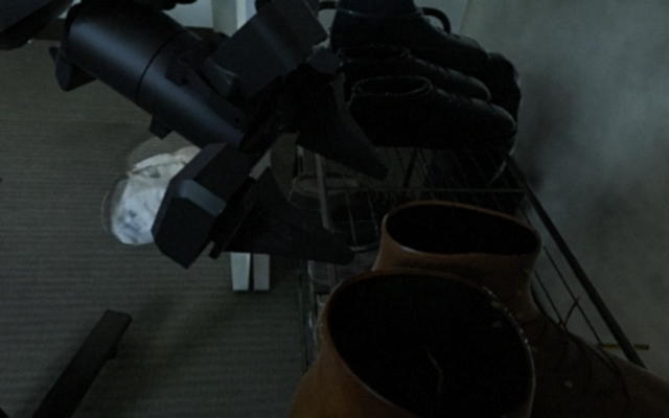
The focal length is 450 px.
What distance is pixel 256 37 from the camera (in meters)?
0.219

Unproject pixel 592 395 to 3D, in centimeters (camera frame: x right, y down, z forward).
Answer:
(18.4, 13.3, 32.1)

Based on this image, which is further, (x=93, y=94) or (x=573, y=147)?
(x=93, y=94)

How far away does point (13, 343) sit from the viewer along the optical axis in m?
0.929

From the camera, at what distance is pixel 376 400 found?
0.188m

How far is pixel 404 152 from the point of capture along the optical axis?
5.264ft

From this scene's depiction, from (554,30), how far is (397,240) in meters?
0.897

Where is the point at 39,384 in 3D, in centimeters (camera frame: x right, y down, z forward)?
(-57.4, 34.0, 87.3)

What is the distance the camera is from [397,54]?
0.711 m

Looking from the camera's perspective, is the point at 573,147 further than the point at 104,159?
No

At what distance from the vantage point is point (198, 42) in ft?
0.864

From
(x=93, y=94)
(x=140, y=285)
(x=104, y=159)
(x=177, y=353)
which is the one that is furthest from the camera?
(x=93, y=94)

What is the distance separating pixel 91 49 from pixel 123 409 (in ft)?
2.657

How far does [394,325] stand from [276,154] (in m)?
1.296

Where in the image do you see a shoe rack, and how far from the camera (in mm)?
(582,279), 496 mm

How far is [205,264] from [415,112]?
28.86 inches

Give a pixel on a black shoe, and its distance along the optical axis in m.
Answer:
(423, 109), 0.611 m

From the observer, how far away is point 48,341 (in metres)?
0.940

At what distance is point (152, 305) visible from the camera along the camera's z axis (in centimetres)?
102.9
